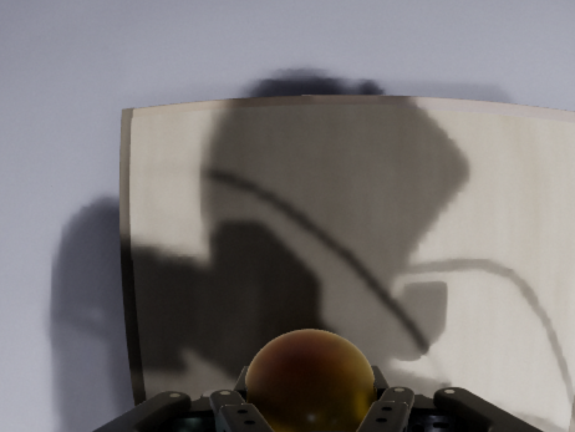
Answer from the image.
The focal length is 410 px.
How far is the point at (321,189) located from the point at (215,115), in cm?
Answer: 7.0 cm
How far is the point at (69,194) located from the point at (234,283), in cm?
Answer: 15.4 cm
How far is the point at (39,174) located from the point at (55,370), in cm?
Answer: 14.9 cm
